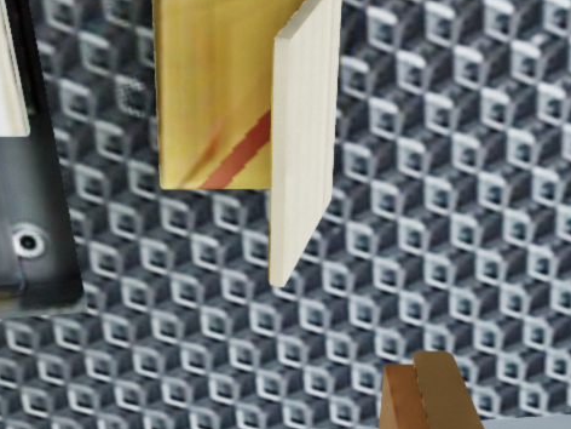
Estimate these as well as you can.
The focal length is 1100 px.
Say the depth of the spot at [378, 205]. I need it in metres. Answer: 0.185 m.
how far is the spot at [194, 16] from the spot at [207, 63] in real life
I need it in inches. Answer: 0.3 in.
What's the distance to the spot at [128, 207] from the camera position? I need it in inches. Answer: 7.2 in.
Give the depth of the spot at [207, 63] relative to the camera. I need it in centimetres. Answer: 16.8 cm.
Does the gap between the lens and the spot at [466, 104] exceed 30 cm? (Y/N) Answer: N.
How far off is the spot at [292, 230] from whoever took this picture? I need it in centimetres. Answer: 15.5 cm.
